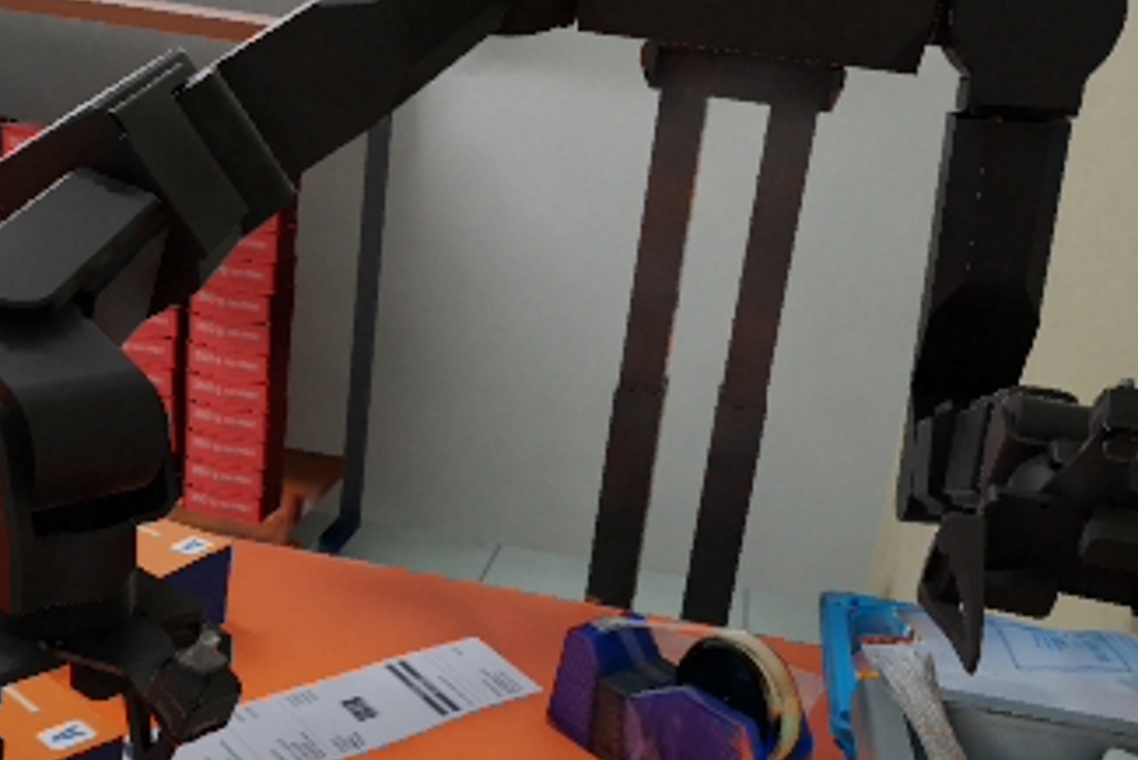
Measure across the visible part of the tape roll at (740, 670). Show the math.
Real size ~ 7.9 cm
Opposite edges: (693, 641), (798, 730)
Size in the image = sqrt((798 - 693)**2 + (730 - 641)**2) = 138 px
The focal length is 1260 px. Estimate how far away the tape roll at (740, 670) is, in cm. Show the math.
Distance from the camera = focal length * real size / size in the image = 1260 * 7.9 / 138 = 72.1 cm
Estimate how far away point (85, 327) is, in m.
0.53
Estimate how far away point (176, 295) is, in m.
0.66
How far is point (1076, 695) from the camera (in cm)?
79.8
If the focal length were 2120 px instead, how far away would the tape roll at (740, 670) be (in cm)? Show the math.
Distance from the camera = focal length * real size / size in the image = 2120 * 7.9 / 138 = 121.4 cm
